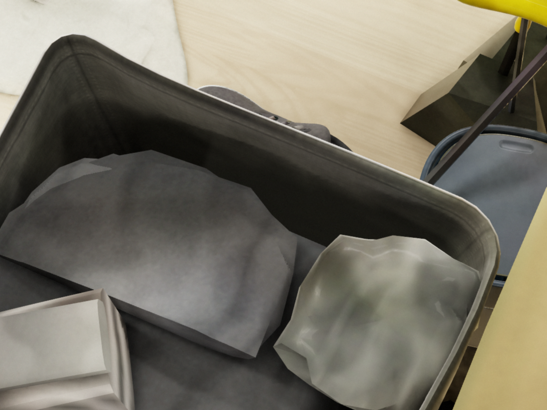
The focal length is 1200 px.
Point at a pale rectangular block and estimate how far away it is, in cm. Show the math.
Location: (50, 336)
Opposite edges: (16, 314), (29, 386)
Span in pixels = √((29 − 16)² + (386 − 314)²) = 73 px
Actual span ≈ 4.1 cm
Depth = focal length × actual span ÷ span in pixels = 1200 × 4.1 ÷ 73 = 67.4 cm
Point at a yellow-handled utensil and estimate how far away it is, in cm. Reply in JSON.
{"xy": [517, 82], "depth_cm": 86.5}
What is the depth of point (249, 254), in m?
0.70
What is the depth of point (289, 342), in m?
0.68
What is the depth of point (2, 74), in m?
1.12
